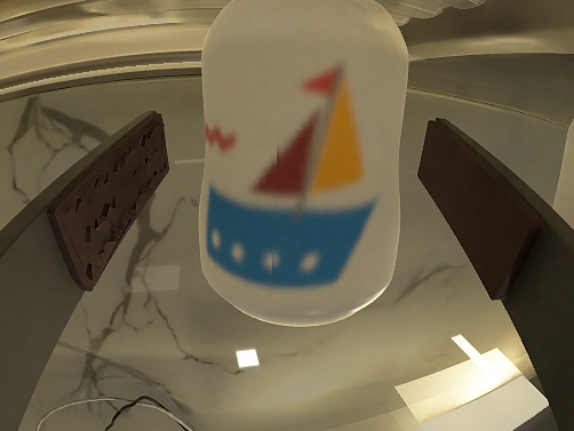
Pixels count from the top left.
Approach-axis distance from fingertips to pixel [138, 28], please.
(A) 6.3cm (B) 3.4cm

(A) 6.3cm

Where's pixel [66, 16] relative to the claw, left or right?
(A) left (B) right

(A) left

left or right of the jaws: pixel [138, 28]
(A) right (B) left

(B) left

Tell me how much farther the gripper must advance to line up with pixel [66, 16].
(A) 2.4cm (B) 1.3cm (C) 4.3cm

(A) 2.4cm

